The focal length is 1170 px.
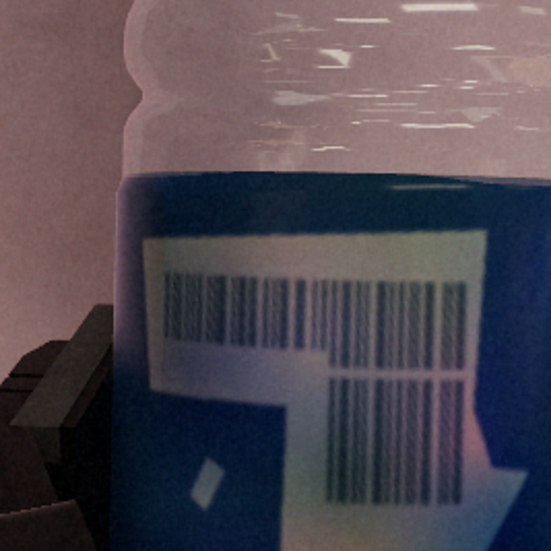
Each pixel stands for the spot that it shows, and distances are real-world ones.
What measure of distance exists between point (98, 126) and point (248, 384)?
144mm

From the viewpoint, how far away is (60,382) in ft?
0.42

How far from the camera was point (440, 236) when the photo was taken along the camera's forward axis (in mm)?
108

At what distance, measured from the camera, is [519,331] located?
10.9cm

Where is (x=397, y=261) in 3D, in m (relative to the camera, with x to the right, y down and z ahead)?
(0.011, -0.001, 0.108)

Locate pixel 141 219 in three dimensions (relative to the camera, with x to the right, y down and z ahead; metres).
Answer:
(-0.014, -0.006, 0.123)

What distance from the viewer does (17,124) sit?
0.25 meters

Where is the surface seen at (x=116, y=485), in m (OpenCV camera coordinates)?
(-0.017, 0.023, 0.130)

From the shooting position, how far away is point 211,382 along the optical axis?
0.12 m

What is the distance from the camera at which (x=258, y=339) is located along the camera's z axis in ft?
0.37

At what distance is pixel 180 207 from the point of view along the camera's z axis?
117mm

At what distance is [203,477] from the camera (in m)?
0.12

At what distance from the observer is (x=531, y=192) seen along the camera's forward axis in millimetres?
109

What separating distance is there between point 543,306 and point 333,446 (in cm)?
2.4
